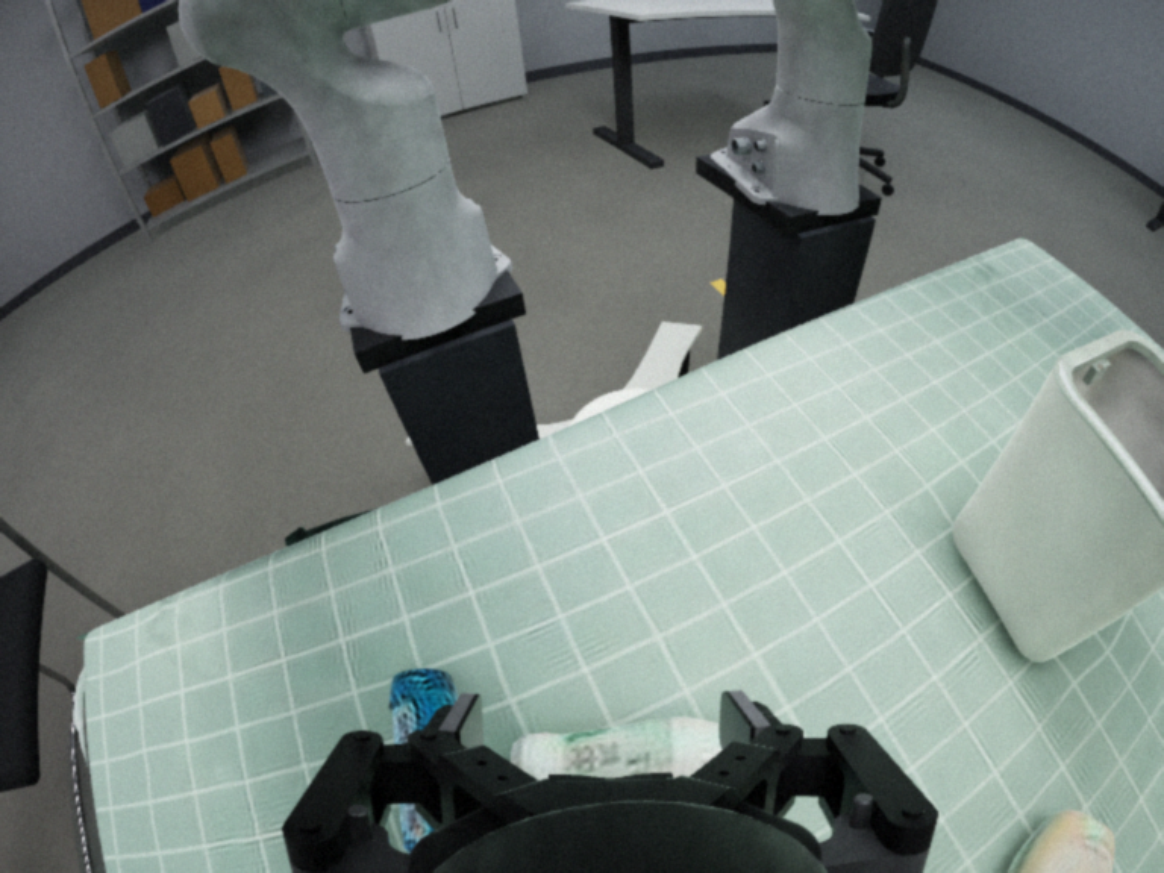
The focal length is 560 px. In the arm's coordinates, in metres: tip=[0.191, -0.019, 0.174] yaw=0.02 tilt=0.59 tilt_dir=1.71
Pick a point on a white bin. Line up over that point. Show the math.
White bin: pixel (1096, 467)
Where the gripper would land: (610, 745)
Gap right in the picture ≈ 0.262 m
Gap up in the picture ≈ 0.078 m
Picture right, in the arm's axes = (cos(yaw), sin(yaw)) = (cos(0.02), sin(0.02)) = (1.000, 0.020)
Picture up, in the arm's axes = (-sin(yaw), cos(yaw)) = (-0.020, 1.000)
Move = gap right * picture right + gap up * picture up = 0.262 * (1.000, 0.020) + 0.078 * (-0.020, 1.000) = (0.260, 0.083) m
Goal = tip + move = (0.191, -0.019) + (0.260, 0.083) = (0.451, 0.064) m
Length of the move = sqrt(0.260^2 + 0.083^2) = 0.273 m
Lined up before moving (within 0.02 m)? 0.273 >= 0.02, so no
